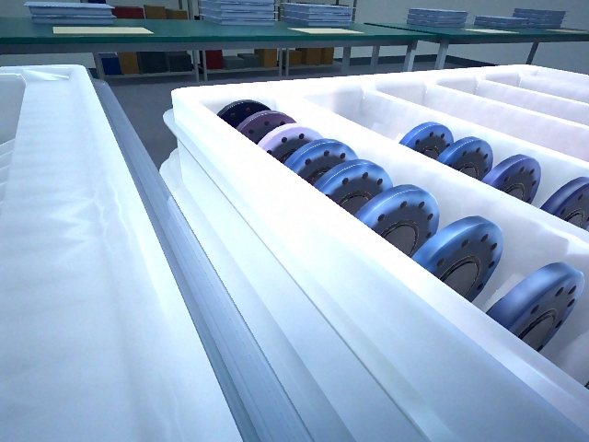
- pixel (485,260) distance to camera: 4.0 in
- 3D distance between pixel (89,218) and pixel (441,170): 4.5 in
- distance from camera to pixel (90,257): 3.2 in
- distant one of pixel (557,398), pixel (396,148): pixel (396,148)
